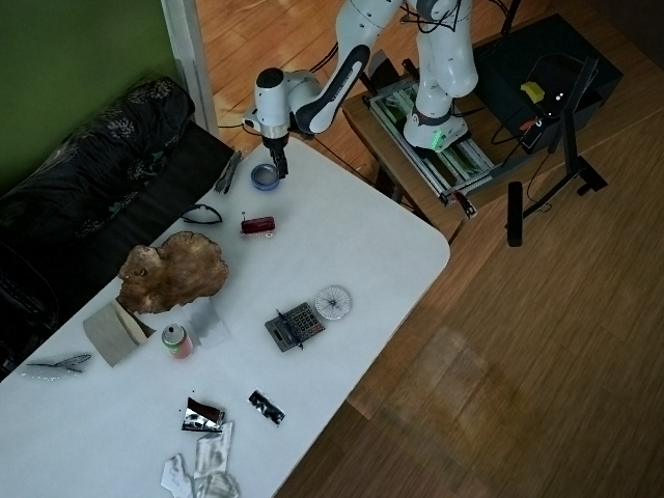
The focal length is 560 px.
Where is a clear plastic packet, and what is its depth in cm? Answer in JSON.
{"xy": [73, 369], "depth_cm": 152.9}
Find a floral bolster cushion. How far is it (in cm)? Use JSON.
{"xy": [134, 146], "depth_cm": 203.5}
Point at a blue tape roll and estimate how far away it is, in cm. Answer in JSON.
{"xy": [272, 187], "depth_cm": 185.0}
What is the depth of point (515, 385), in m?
2.351
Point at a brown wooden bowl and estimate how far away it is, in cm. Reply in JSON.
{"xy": [191, 266], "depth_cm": 169.2}
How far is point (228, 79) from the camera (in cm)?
302.1
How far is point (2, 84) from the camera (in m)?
1.661
